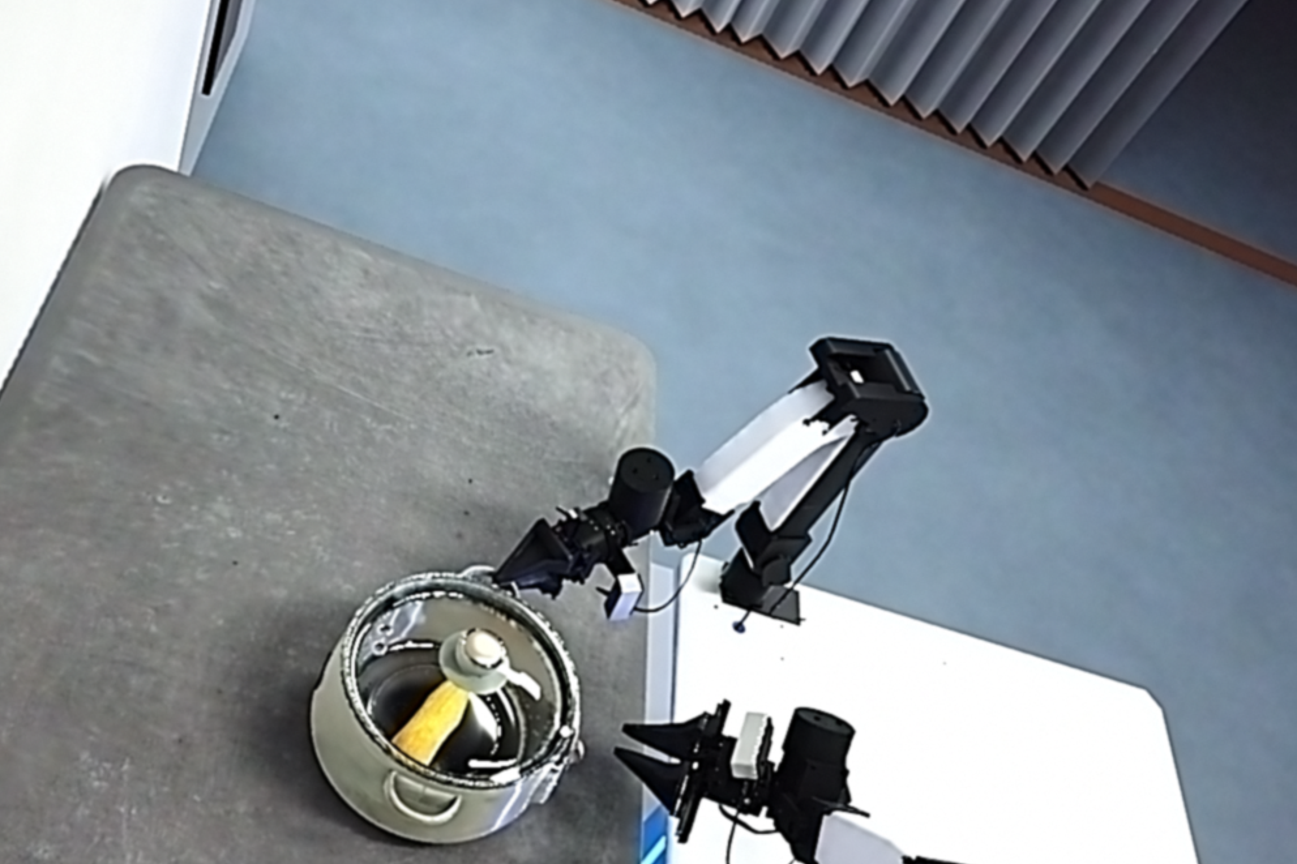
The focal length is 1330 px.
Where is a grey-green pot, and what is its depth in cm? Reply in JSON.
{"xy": [452, 821], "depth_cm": 125.6}
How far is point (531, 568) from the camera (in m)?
1.39
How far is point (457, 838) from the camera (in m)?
1.29
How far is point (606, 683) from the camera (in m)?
1.52
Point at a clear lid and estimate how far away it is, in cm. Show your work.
Position in the image: (480, 659)
Edge pixels: (350, 625), (571, 735)
Span in the image = √((571 − 350)² + (735 − 625)²) = 247 px
Actual span ≈ 23.5 cm
Depth = focal length × actual span ÷ span in the image = 1330 × 23.5 ÷ 247 = 126.5 cm
